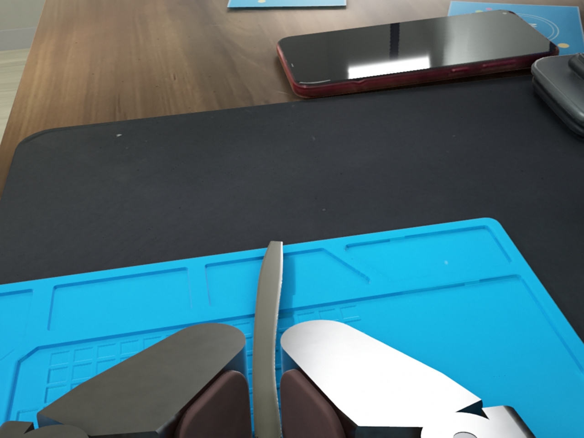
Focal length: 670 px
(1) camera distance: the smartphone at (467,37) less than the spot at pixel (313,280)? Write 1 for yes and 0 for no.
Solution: 0
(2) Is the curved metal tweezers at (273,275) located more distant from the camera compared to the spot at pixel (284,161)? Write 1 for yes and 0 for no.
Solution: 0
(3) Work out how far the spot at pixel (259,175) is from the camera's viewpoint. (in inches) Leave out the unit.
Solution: 12.4
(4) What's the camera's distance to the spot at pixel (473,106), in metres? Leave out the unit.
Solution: 0.363
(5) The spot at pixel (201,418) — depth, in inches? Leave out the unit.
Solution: 6.0
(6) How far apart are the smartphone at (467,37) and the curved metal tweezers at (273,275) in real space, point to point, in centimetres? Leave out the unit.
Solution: 24.6
